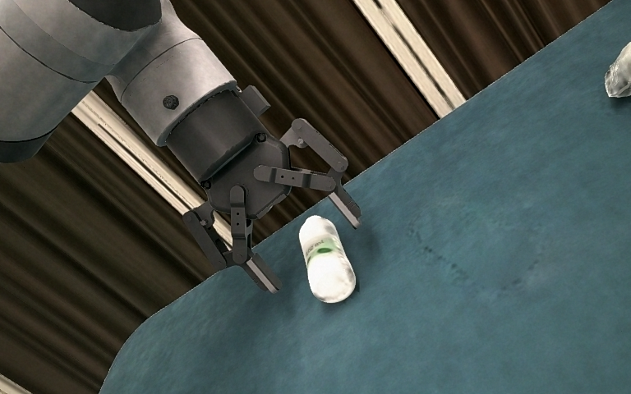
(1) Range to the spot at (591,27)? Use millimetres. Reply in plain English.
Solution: The depth is 510 mm.
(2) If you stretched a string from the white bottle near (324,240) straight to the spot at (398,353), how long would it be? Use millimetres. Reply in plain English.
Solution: It comes to 138 mm.
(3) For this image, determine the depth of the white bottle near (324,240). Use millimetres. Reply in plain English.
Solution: Looks like 492 mm.
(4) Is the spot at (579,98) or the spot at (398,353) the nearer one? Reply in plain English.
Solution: The spot at (398,353) is in front.
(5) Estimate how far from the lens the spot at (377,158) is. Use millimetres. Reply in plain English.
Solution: It's about 1057 mm away.
